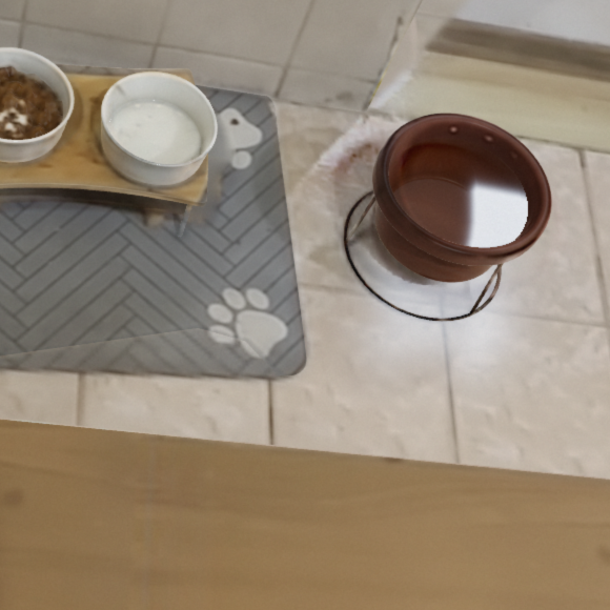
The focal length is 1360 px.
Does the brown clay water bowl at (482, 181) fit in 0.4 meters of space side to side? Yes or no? Yes
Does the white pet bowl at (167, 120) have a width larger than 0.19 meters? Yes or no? No
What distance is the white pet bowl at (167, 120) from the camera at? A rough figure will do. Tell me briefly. Looks like 1.5 meters.
